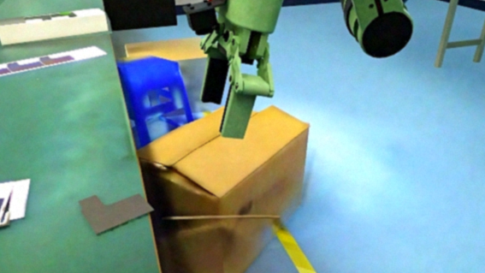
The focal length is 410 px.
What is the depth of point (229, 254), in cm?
133.4
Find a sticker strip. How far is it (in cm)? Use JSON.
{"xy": [33, 63], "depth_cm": 88.9}
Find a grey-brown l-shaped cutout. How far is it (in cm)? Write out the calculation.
Position in the image: (97, 210)
Edge pixels: (85, 218), (141, 195)
Apparent size = sqrt((141 - 85)^2 + (218 - 195)^2) = 61 px
Actual size: about 6.5 cm
Distance from the camera = focal length * actual size / apparent size = 410 * 6.5 / 61 = 43.7 cm
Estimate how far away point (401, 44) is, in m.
0.51
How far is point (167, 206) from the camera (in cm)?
135.8
